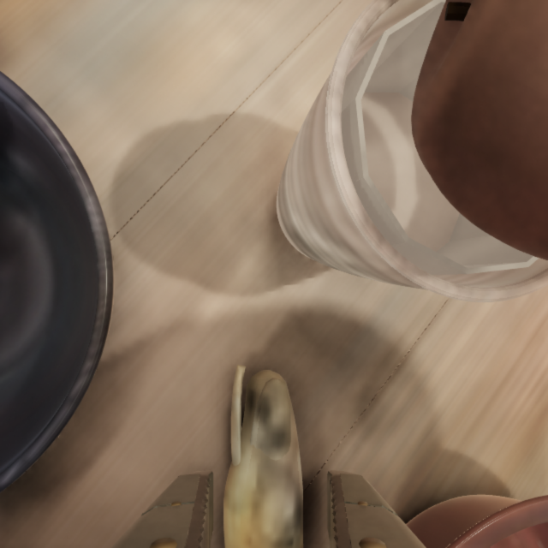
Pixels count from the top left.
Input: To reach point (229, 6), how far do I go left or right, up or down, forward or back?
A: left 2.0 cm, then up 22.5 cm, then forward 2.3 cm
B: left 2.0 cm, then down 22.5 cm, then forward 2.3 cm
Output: A: left 2.0 cm, then up 22.5 cm, then forward 2.3 cm
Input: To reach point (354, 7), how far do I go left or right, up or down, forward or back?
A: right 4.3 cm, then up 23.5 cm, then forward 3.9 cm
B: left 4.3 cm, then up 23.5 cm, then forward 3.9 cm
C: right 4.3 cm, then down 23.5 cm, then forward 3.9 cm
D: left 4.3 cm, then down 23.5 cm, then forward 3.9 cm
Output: A: right 4.3 cm, then up 23.5 cm, then forward 3.9 cm
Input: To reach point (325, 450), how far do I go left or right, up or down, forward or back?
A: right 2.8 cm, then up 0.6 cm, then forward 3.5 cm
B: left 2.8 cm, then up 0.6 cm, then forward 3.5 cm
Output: A: right 2.8 cm, then up 0.6 cm, then forward 3.5 cm
